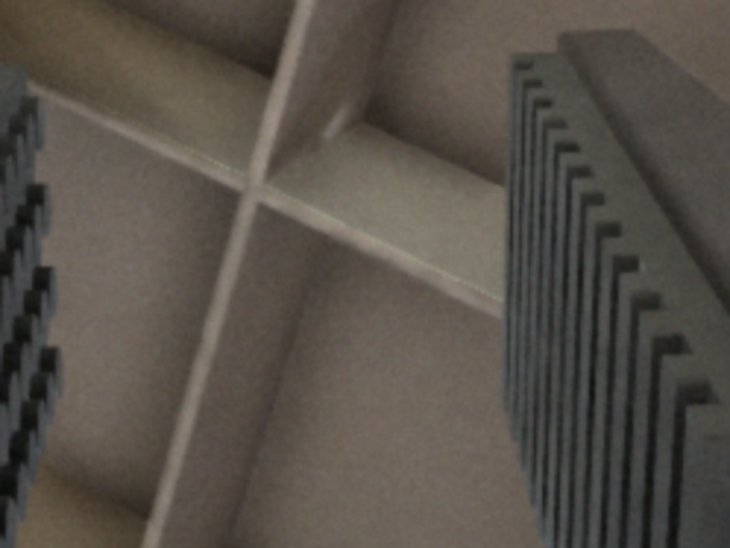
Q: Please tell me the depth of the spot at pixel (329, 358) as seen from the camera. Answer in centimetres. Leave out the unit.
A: 25
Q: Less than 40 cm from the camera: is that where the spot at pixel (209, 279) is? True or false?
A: True
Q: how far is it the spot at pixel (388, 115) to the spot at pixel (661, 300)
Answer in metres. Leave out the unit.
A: 0.17
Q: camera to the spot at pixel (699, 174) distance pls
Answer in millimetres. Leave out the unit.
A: 77
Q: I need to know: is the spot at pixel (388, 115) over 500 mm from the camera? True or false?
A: False
